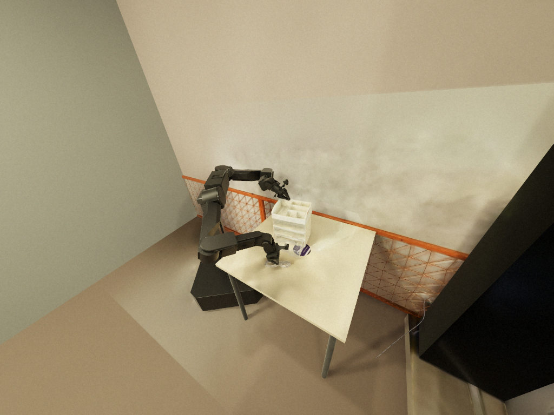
What depth does the camera see the white drawer organizer at 295,216 at? Approx. 1090 mm.
Determine whether the surface at 307,229 or the surface at 215,285 is closer to the camera. The surface at 307,229.
what is distance of the surface at 213,224 to the camera Approx. 913 mm.
How far away from the viewer does the surface at 221,185 sit? Approx. 1124 mm.
